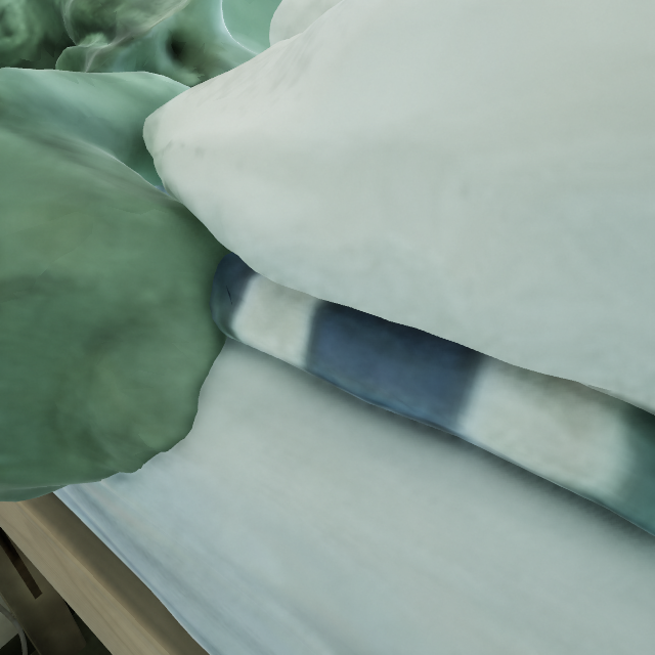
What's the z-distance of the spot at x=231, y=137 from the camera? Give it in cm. 8.1 cm.
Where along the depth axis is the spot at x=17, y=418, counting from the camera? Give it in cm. 9.5 cm.
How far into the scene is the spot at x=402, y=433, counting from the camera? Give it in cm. 8.7 cm.
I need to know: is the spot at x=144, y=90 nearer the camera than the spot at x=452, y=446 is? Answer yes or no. No.
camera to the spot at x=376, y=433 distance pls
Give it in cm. 8.7 cm.
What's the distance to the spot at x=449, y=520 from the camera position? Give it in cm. 7.3 cm.
